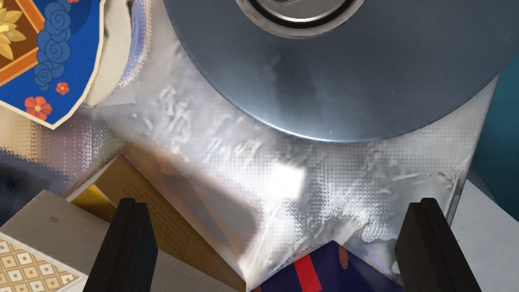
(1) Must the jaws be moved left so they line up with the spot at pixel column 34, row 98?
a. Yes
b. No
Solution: a
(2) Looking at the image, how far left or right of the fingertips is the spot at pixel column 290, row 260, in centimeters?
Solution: 1.9 centimeters right
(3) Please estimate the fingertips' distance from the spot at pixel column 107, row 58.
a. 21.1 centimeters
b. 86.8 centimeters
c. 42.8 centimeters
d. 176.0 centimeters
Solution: a
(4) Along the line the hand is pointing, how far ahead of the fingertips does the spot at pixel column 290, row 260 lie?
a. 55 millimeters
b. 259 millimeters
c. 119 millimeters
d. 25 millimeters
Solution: c
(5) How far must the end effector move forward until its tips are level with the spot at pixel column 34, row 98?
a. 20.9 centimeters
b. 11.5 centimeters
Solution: b
